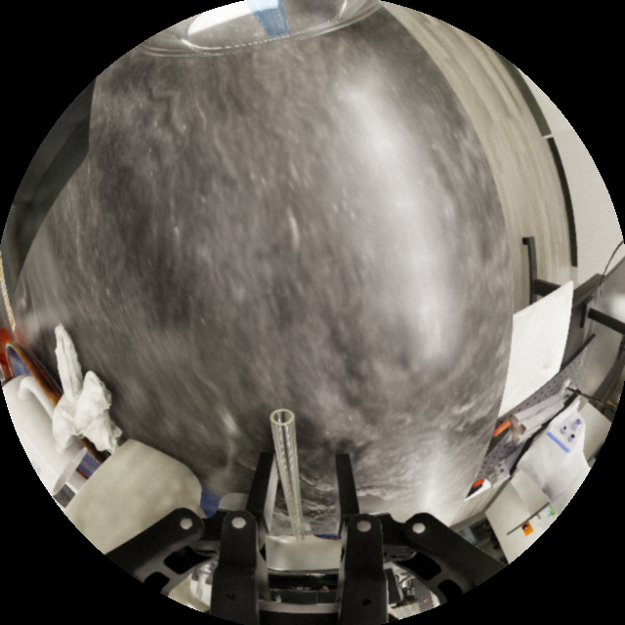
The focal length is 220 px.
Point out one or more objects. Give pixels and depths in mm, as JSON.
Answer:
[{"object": "straw", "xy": [288, 479], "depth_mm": 93}, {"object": "crumpled white tissue", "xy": [86, 405], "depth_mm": 73}]

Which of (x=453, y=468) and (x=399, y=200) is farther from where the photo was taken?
(x=453, y=468)

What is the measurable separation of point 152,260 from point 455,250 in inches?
4.67

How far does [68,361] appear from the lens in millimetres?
74

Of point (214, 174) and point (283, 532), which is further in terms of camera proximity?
point (283, 532)

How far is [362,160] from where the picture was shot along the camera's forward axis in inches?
2.41

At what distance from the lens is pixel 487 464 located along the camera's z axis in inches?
12.05

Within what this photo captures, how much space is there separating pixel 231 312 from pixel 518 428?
484 millimetres

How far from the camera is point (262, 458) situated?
0.086 metres

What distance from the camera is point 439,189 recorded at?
63mm

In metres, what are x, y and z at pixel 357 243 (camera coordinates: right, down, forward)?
(0.015, -0.023, 0.070)

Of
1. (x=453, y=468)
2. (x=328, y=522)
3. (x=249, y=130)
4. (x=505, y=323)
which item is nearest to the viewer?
(x=249, y=130)

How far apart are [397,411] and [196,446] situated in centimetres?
11.4

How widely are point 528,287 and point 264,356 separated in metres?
1.688

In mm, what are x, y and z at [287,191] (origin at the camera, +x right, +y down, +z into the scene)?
(-8, -40, 65)

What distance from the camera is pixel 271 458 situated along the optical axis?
8.7 cm

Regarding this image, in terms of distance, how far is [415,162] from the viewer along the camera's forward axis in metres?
0.061

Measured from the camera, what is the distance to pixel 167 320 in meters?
0.078
